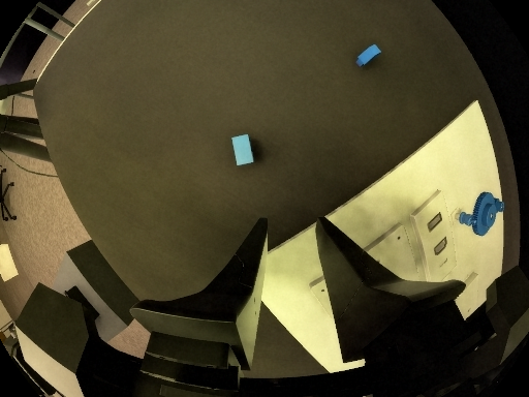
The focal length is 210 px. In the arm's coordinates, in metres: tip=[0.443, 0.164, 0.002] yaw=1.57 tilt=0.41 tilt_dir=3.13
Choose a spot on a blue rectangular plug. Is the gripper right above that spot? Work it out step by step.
Blue rectangular plug: pixel (244, 156)
Where the gripper would land: (281, 203)
Gap right in the image ~ -0.029 m
Gap up in the image ~ 0.040 m
Image right, in the arm's axes = (cos(yaw), sin(yaw)) = (cos(1.57), sin(1.57)) = (0.001, 1.000)
Image up, in the arm's axes = (-sin(yaw), cos(yaw)) = (-1.000, 0.001)
Move = gap right * image right + gap up * image up = -0.029 * (0.001, 1.000) + 0.040 * (-1.000, 0.001) = (-0.040, -0.029) m
Target = tip + move = (0.443, 0.164) + (-0.040, -0.029) = (0.403, 0.135) m
Length of the move = sqrt((-0.040)**2 + (-0.029)**2) = 0.049 m
Lined up (within 0.02 m)? 0.049 >= 0.02, so no
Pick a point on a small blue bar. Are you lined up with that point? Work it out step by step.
Small blue bar: pixel (372, 54)
Where the gripper would land: (281, 203)
Gap right in the image ~ 0.082 m
Gap up in the image ~ 0.138 m
Image right, in the arm's axes = (cos(yaw), sin(yaw)) = (cos(1.57), sin(1.57)) = (0.001, 1.000)
Image up, in the arm's axes = (-sin(yaw), cos(yaw)) = (-1.000, 0.001)
Move = gap right * image right + gap up * image up = 0.082 * (0.001, 1.000) + 0.138 * (-1.000, 0.001) = (-0.138, 0.082) m
Target = tip + move = (0.443, 0.164) + (-0.138, 0.082) = (0.305, 0.246) m
Length of the move = sqrt((-0.138)**2 + 0.082**2) = 0.161 m
Lined up (within 0.02 m)? 0.161 >= 0.02, so no
